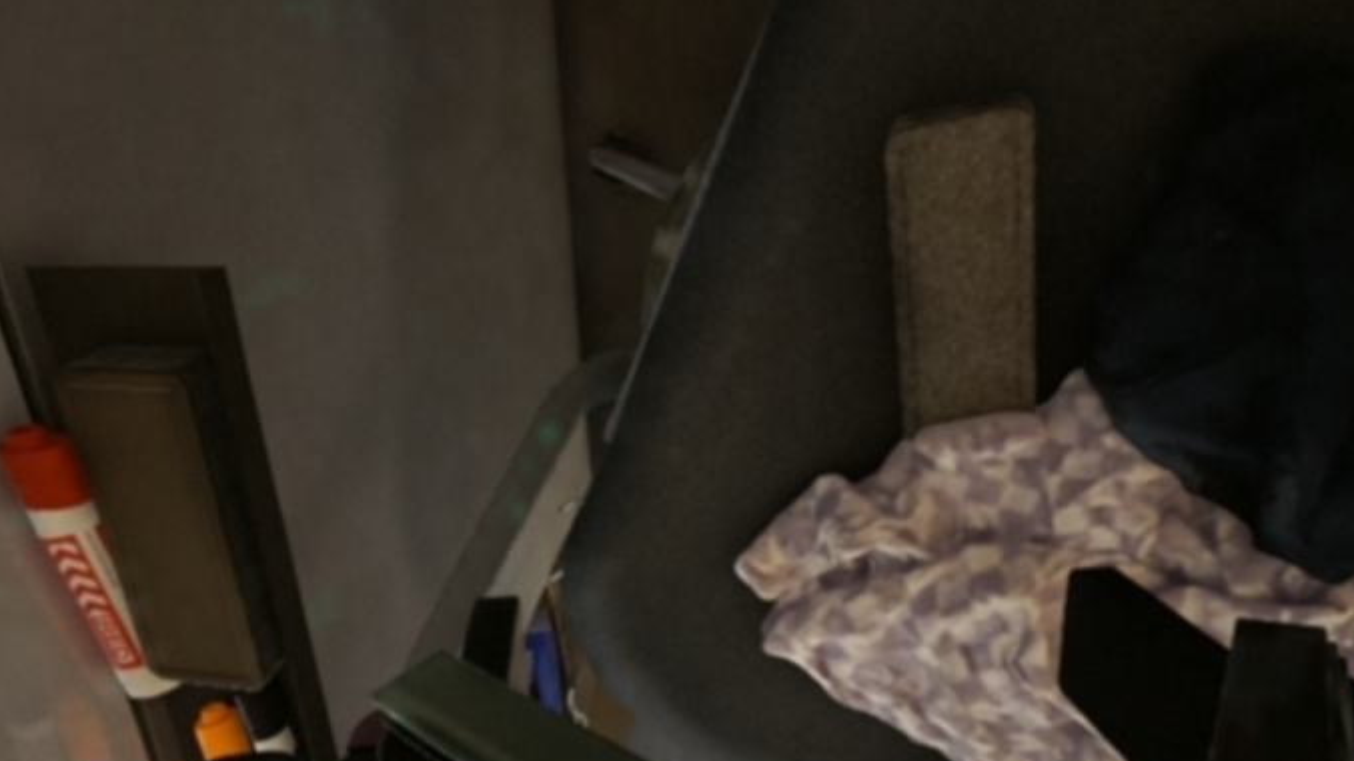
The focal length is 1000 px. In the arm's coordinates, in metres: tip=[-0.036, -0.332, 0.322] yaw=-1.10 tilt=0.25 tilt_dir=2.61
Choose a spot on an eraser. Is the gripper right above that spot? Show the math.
Eraser: at (175, 473)
Going straight down, the gripper lands at: (792, 236)
Offset right in the image ≈ -0.202 m
Offset up in the image ≈ -0.045 m
Image right, in the arm's axes = (cos(yaw), sin(yaw)) = (cos(-1.10), sin(-1.10)) = (0.454, -0.891)
Image up, in the arm's axes = (-sin(yaw), cos(yaw)) = (0.891, 0.454)
Move = offset right × image right + offset up × image up = -0.202 × (0.454, -0.891) + (-0.045) × (0.891, 0.454) = (-0.132, 0.160) m
Goal = tip + move = (-0.036, -0.332) + (-0.132, 0.160) = (-0.168, -0.172) m
Length of the move = √((-0.132)² + 0.160²) = 0.207 m
Lined up (within 0.02 m)? 0.207 ≥ 0.02, so no
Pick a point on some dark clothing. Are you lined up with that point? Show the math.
Dark clothing: at (1320, 365)
Going straight down, the gripper lands at: (792, 236)
Offset right in the image ≈ 0.189 m
Offset up in the image ≈ -0.034 m
Image right, in the arm's axes = (cos(yaw), sin(yaw)) = (cos(-1.10), sin(-1.10)) = (0.454, -0.891)
Image up, in the arm's axes = (-sin(yaw), cos(yaw)) = (0.891, 0.454)
Move = offset right × image right + offset up × image up = 0.189 × (0.454, -0.891) + (-0.034) × (0.891, 0.454) = (0.056, -0.184) m
Goal = tip + move = (-0.036, -0.332) + (0.056, -0.184) = (0.020, -0.516) m
Length of the move = √(0.056² + (-0.184)²) = 0.192 m
Lined up (within 0.02 m)? 0.192 ≥ 0.02, so no
